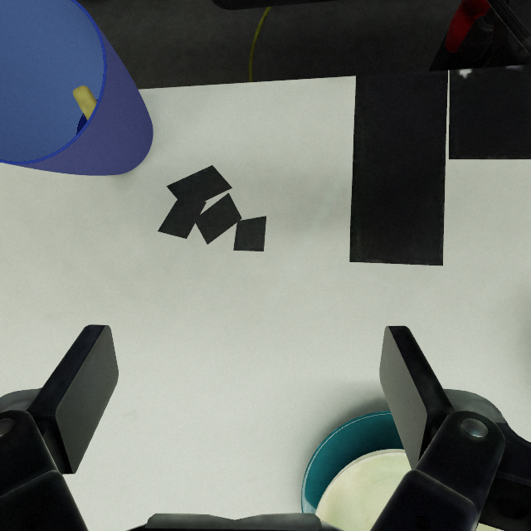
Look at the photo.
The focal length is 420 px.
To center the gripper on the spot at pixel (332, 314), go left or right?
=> right
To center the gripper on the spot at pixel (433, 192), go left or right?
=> right
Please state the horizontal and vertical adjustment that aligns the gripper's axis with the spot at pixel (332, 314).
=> right by 43mm and down by 44mm
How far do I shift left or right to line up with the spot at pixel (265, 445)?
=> right by 6mm
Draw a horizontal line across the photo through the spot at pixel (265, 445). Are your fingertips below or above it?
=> above
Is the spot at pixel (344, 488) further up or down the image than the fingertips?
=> down
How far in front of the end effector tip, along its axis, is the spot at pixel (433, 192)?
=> approximately 103mm
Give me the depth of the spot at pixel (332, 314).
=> approximately 237mm
